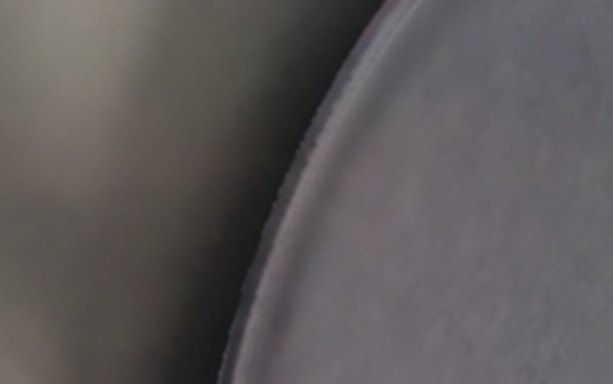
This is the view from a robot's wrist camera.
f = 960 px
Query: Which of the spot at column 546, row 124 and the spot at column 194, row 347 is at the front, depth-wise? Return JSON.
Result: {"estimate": "spot at column 194, row 347"}
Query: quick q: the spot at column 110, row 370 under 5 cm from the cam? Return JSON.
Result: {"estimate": false}
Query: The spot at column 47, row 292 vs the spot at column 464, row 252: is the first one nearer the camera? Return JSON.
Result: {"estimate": true}
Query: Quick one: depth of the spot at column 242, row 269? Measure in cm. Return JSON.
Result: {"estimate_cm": 13.2}
